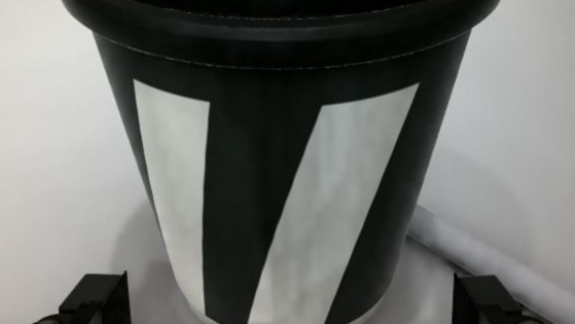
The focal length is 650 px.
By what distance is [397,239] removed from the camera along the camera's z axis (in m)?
0.15

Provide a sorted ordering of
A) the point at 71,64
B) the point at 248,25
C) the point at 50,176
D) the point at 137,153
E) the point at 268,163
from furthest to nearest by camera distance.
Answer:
the point at 71,64
the point at 50,176
the point at 137,153
the point at 268,163
the point at 248,25

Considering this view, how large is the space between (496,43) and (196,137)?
0.740 ft

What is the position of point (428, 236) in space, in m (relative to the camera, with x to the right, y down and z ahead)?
(0.041, 0.021, 0.186)

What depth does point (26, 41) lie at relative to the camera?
0.31 metres

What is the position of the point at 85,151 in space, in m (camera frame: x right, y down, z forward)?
(-0.073, -0.004, 0.233)

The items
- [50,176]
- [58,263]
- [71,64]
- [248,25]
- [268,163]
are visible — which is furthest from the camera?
[71,64]

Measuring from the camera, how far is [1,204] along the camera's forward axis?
209 millimetres

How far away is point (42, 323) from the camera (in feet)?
0.38

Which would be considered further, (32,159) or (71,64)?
(71,64)

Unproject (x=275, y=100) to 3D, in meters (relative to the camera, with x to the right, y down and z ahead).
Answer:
(-0.002, -0.010, 0.107)

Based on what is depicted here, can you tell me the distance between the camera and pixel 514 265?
0.17 m

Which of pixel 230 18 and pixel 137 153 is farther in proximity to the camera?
pixel 137 153

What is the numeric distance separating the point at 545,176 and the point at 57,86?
19.5 centimetres

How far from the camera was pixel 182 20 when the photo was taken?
9.8 cm

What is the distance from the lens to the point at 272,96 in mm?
107

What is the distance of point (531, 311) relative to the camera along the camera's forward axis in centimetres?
17.2

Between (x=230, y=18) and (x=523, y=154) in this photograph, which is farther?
(x=523, y=154)

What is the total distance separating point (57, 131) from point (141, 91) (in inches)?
5.53

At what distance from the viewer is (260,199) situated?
12.4 cm

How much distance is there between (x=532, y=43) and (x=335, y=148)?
0.22 metres

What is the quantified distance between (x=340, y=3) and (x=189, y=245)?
0.220 feet

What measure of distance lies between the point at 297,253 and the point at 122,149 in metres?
0.12
